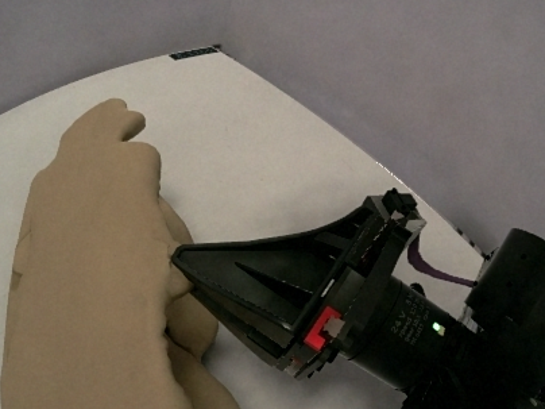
Operator: Report the depth value at the spot at 235,128.
Robot: I'd estimate 446 millimetres.
Operator: the depth at the spot at 167,321?
Robot: Depth: 223 millimetres.
Operator: distance from camera to the spot at 27,398?
Robot: That's 123 millimetres.
Operator: am i right that the spot at 348,334 is further from camera than the spot at 150,226
Reply YES or NO.
Robot: NO.
